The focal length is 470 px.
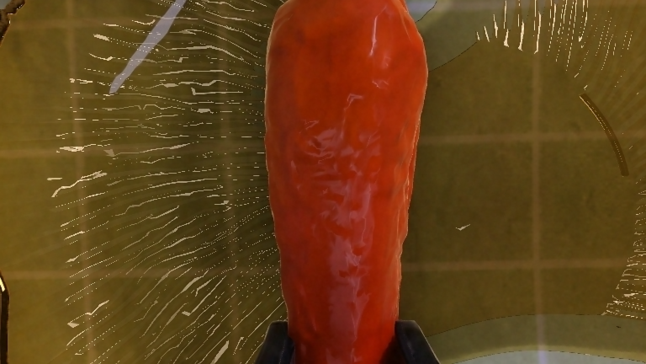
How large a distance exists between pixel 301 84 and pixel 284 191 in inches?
0.96

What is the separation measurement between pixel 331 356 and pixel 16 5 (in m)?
0.11

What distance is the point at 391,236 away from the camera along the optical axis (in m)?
0.11

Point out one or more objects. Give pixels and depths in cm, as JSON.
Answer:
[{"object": "orange carrot", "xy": [341, 177], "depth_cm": 10.0}]

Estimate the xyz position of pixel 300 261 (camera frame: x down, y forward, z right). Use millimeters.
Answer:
(18, 108, -5)

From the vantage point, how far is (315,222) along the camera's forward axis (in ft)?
0.34

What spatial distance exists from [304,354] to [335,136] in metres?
0.05

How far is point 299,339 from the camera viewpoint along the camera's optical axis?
111mm

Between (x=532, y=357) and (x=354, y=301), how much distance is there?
0.07 metres

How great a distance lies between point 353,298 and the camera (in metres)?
0.10

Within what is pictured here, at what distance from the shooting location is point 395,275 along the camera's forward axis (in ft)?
0.37

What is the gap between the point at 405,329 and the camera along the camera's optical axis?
115 millimetres

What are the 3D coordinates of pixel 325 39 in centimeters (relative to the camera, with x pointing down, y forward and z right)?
(-2.9, 9.7, 0.0)

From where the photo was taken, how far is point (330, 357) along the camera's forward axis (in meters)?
0.11

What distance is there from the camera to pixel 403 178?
10.7cm
